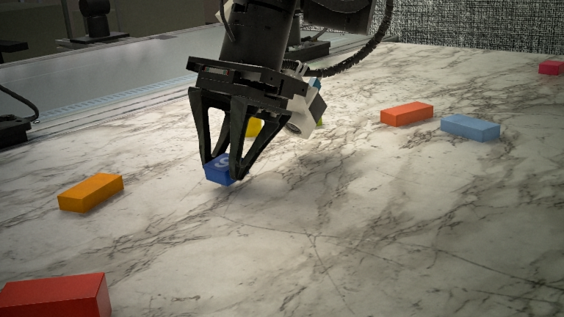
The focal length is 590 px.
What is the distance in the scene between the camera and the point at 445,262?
411 mm

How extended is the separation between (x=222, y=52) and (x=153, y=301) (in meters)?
0.239

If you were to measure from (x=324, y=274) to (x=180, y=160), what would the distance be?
0.282 meters

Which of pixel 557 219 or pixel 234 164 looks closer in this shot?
pixel 557 219

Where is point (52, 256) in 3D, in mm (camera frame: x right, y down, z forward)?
(-176, 75, 455)

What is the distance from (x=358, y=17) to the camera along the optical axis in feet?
1.669

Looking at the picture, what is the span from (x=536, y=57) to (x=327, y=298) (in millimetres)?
792

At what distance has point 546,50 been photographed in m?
1.100

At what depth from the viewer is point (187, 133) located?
726 millimetres

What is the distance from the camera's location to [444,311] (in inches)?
14.11

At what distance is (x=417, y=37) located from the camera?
1.266 metres

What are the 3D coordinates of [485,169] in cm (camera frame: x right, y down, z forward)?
(19.4, 1.0, 56.3)

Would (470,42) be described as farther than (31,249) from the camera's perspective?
Yes

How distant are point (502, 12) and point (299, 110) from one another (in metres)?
0.712

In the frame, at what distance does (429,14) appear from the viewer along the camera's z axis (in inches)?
48.52

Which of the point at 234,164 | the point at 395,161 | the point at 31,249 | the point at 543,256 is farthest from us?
the point at 395,161

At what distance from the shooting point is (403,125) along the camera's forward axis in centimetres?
70.1
